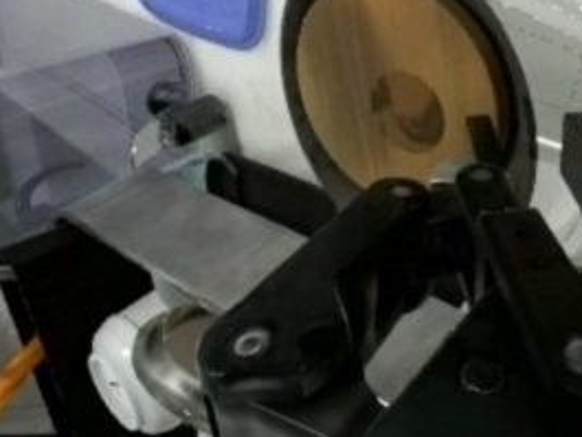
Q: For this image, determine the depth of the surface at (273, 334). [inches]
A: 3.4 inches
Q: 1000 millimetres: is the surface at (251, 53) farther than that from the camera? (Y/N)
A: N
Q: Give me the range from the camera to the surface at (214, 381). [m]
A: 0.085 metres
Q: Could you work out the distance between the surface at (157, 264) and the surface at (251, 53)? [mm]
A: 160 millimetres
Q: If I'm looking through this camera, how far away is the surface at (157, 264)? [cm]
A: 33.7 centimetres
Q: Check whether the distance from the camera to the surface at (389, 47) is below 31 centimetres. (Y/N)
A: Y
